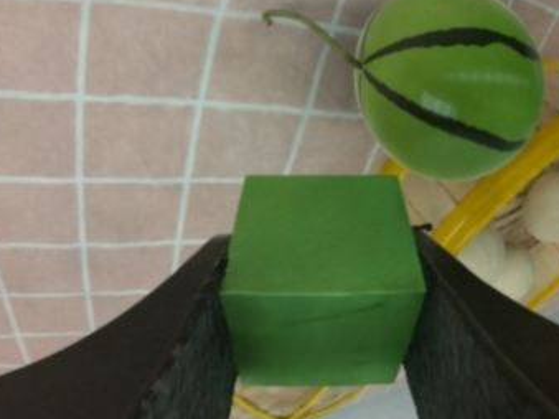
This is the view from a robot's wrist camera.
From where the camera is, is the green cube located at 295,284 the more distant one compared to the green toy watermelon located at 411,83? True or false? false
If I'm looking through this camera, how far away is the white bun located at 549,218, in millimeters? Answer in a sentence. In this image, the depth of the white bun located at 549,218 is roughly 234 mm.
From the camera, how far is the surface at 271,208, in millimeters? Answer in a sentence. The camera is separated from the surface at 271,208 by 86 mm.
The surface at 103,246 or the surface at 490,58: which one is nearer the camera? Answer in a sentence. Of the surface at 103,246 and the surface at 490,58, the lower depth value goes to the surface at 490,58.
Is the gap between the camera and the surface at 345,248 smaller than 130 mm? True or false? true
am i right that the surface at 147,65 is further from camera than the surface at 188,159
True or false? false
